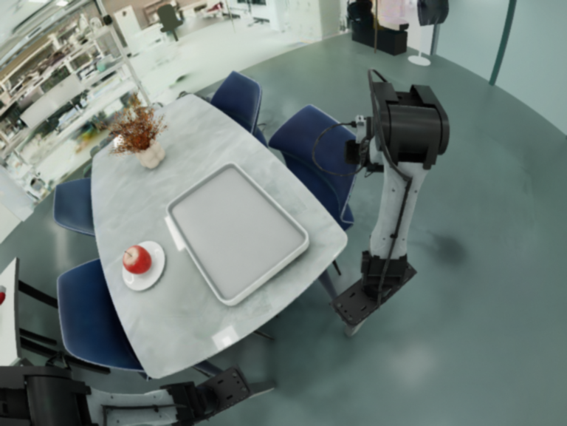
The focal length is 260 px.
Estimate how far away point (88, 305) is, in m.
0.670
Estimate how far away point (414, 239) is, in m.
1.367
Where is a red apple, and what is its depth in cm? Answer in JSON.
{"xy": [134, 265], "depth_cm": 61.4}
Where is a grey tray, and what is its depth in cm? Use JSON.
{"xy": [234, 207], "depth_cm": 73.6}
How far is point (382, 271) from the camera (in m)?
0.452
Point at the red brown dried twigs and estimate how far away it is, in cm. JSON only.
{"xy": [146, 140], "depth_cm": 85.2}
